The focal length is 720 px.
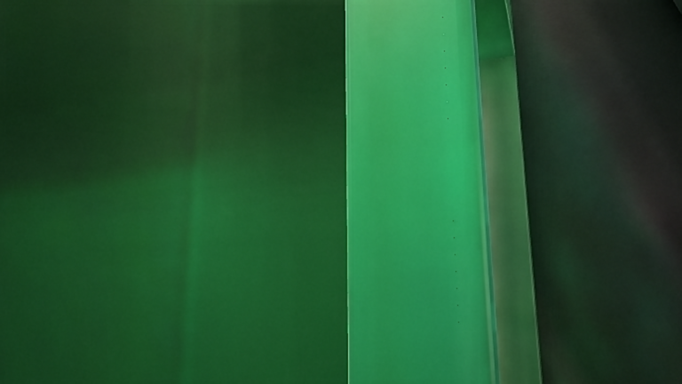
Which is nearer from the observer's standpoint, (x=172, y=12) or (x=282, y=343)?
(x=282, y=343)

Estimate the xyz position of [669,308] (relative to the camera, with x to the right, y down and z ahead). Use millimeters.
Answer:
(79, 28, 173)

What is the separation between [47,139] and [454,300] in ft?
0.656

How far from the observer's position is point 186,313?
0.674 feet

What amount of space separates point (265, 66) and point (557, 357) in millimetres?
119

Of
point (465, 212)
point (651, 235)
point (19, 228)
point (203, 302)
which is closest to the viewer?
point (465, 212)

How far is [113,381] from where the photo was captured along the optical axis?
0.207 metres

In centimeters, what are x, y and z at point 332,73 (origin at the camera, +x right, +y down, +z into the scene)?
(-0.3, -3.5, 21.3)

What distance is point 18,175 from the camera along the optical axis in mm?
238

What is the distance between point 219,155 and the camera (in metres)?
0.217

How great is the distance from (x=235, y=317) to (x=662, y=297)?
0.366 feet

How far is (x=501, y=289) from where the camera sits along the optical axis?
0.577ft

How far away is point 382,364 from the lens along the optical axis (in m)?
0.075

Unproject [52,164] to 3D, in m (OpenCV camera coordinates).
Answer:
(-0.095, -0.009, 0.235)

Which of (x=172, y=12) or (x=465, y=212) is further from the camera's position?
(x=172, y=12)

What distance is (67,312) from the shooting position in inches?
8.57

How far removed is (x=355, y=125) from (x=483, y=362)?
0.030 metres

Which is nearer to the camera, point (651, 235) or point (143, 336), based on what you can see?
point (651, 235)

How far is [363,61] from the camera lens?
0.280 ft

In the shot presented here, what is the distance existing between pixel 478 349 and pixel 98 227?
6.91 inches

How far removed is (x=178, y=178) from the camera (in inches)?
8.62

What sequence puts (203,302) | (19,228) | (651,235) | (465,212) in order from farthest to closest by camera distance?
1. (19,228)
2. (203,302)
3. (651,235)
4. (465,212)
